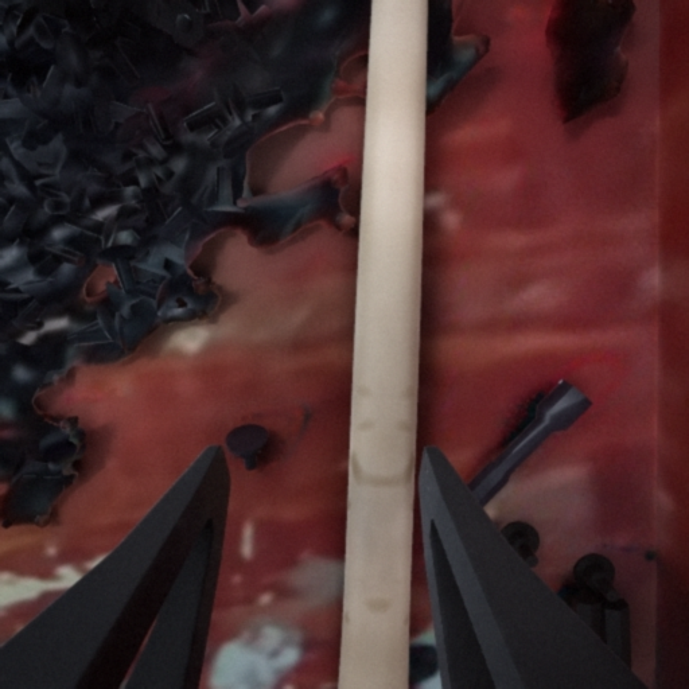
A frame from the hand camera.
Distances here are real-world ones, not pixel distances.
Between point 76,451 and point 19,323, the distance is four centimetres.
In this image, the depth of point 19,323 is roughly fourteen centimetres.
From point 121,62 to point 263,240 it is six centimetres.
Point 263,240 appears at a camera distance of fourteen centimetres.
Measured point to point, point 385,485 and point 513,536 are five centimetres apart.
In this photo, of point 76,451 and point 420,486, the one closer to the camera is point 420,486.
